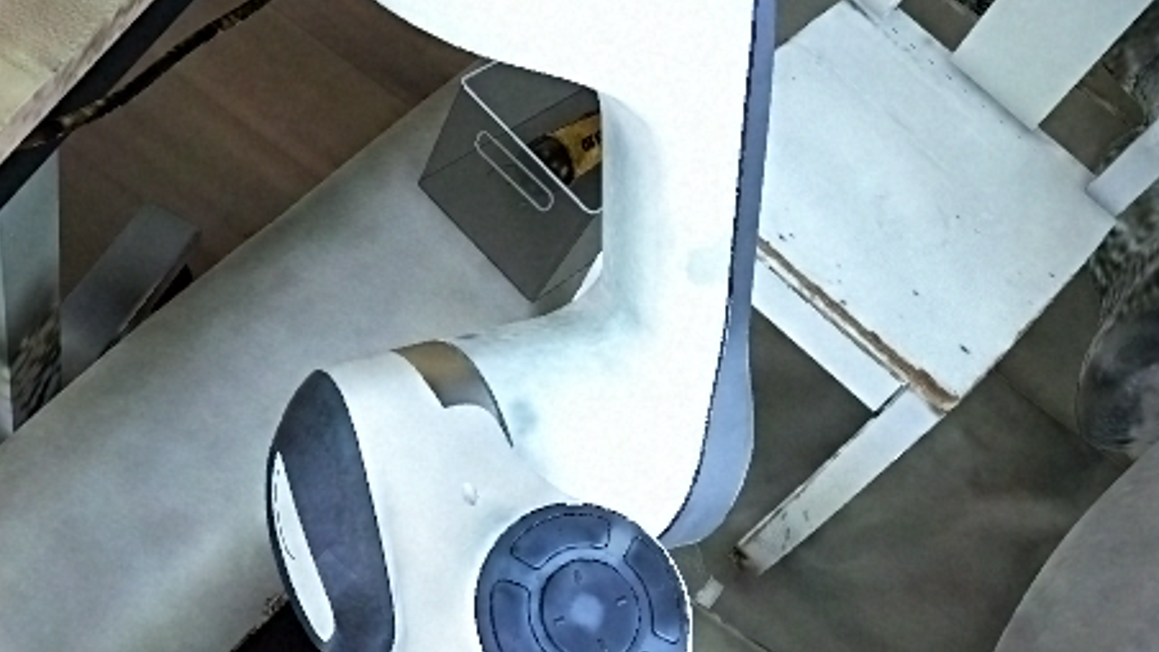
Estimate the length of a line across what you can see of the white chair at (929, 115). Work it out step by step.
Real size: about 27.0 cm
Endpoints: (825, 12), (1081, 266)
Size in the image = sqrt((1081 - 825)^2 + (266 - 12)^2) = 361 px
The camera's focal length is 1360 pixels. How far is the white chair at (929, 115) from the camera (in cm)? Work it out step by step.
Distance from the camera = focal length * real size / size in the image = 1360 * 27.0 / 361 = 101.7 cm
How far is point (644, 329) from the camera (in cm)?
48.1
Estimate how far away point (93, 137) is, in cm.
165.7
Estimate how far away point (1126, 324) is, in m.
1.106
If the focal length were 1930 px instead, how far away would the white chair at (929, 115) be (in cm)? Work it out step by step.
Distance from the camera = focal length * real size / size in the image = 1930 * 27.0 / 361 = 144.3 cm
